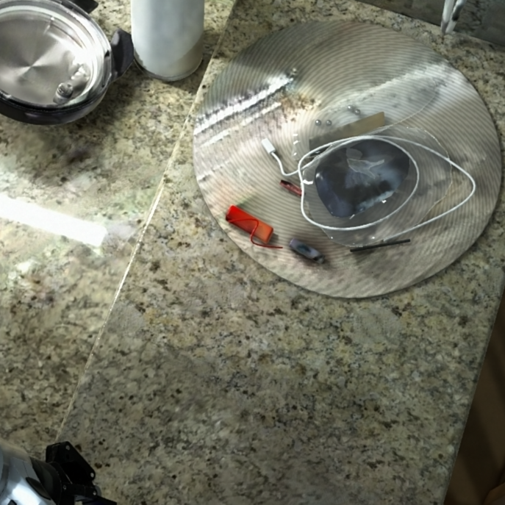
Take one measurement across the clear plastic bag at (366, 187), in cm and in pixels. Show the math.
Actual span ≈ 21.8 cm
Opposite edges: (309, 210), (449, 156)
Span in the image = √((449 − 309)² + (210 − 156)²) = 150 px
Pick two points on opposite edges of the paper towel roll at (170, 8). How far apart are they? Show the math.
Actual span ≈ 10.6 cm
Opposite edges: (131, 8), (204, 8)
Span in the image = 204 − 131 = 73 px
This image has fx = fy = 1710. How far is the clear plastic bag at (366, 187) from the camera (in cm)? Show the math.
Depth = focal length × actual span / span in the image = 1710 × 21.8 / 150 = 248.5 cm
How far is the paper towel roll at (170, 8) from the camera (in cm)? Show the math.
Depth = focal length × actual span / span in the image = 1710 × 10.6 / 73 = 248.3 cm
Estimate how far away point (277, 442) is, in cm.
222.8
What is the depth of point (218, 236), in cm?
236.1
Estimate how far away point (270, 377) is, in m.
2.270
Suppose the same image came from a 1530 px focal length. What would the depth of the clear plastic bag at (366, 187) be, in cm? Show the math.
Depth = focal length × actual span / span in the image = 1530 × 21.8 / 150 = 222.4 cm
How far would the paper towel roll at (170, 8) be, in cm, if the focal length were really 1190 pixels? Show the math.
Depth = focal length × actual span / span in the image = 1190 × 10.6 / 73 = 172.8 cm
